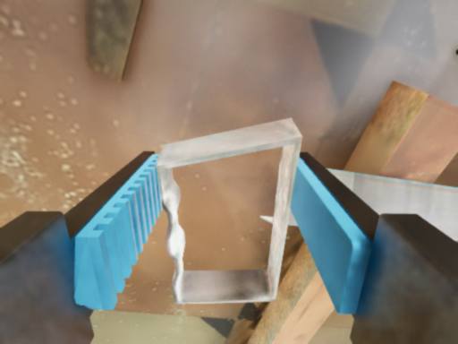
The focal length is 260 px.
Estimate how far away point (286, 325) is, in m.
0.25
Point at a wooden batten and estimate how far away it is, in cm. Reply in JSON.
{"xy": [390, 140], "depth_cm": 16.0}
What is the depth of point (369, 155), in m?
0.17
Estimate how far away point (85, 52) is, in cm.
14.0
